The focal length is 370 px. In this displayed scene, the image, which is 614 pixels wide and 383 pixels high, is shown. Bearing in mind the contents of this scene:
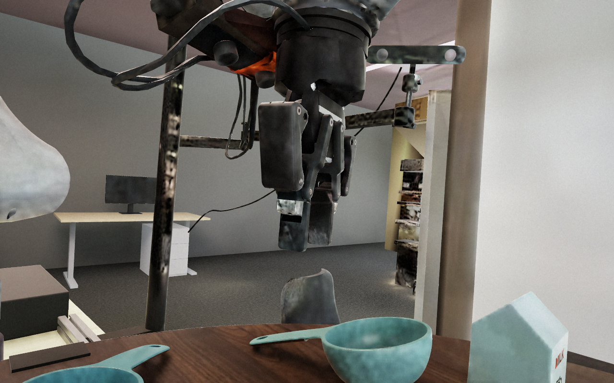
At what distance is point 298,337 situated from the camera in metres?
0.299

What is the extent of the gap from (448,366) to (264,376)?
0.524 ft

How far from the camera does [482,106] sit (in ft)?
5.175

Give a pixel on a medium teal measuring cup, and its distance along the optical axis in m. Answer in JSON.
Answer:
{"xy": [404, 350], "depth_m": 0.241}

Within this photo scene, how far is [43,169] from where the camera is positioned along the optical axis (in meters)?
0.454

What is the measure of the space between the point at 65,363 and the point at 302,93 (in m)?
0.271

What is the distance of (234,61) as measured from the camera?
30.8 cm

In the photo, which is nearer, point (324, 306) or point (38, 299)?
point (38, 299)

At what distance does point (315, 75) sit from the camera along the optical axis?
0.264 meters

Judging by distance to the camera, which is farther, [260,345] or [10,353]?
[10,353]

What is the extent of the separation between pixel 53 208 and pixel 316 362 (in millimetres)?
403

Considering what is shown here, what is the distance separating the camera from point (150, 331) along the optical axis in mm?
847

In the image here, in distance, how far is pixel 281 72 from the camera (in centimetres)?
28.0

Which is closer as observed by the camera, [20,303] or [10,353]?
[10,353]

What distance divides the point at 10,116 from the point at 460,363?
56.6 cm

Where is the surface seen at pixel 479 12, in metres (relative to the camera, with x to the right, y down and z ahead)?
(0.753, -0.780, 1.600)

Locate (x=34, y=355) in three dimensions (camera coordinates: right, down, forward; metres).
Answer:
(-0.210, 0.126, 0.283)

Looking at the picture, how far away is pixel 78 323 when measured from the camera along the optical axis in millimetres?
832
